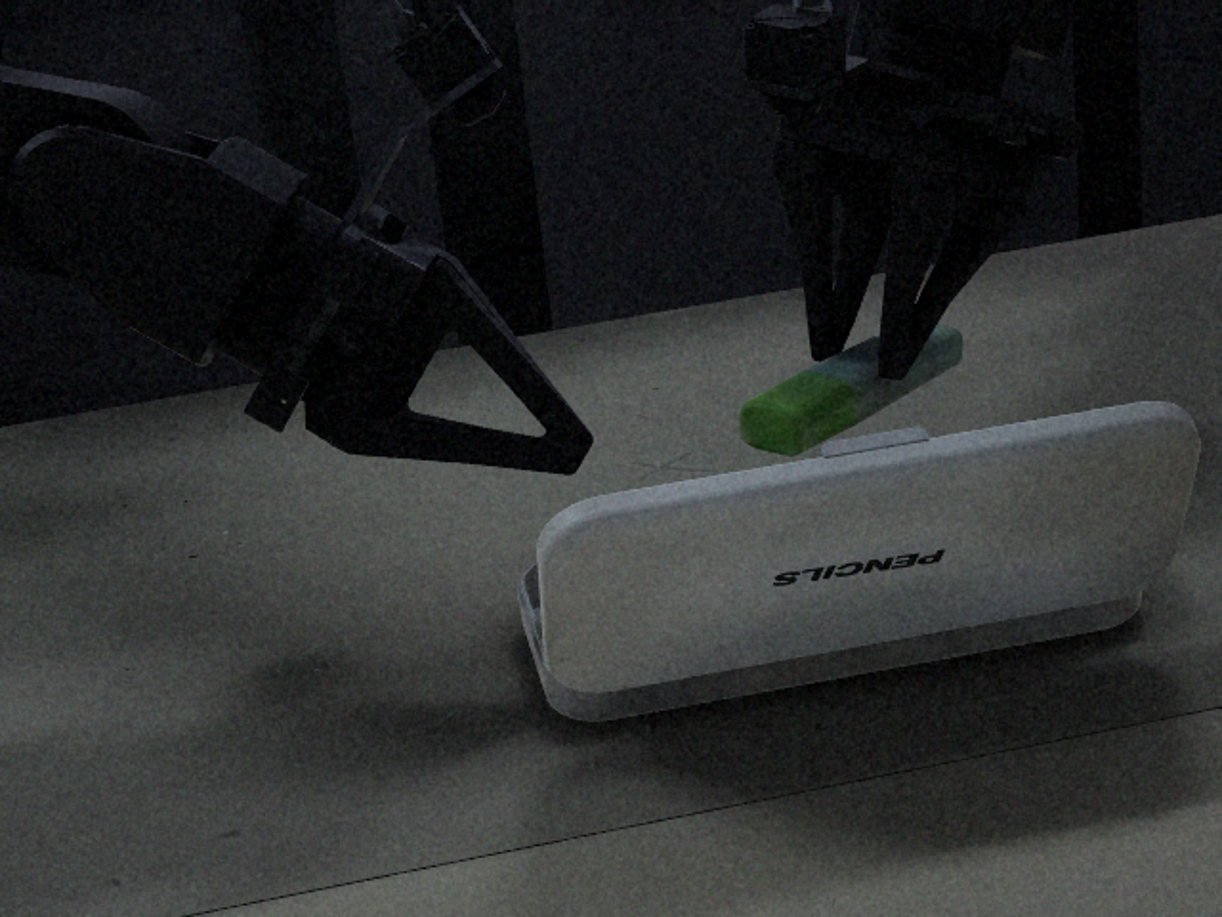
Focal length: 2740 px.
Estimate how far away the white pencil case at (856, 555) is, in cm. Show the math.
Physical size ≈ 20.8 cm
Edge pixels: (521, 617), (1191, 494)
Size in pixels = √((1191 − 521)² + (617 − 494)²) = 681 px
Depth = focal length × physical size ÷ size in pixels = 2740 × 20.8 ÷ 681 = 83.7 cm
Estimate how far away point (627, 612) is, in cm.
82.3
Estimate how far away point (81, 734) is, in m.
0.902
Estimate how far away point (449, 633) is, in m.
0.939
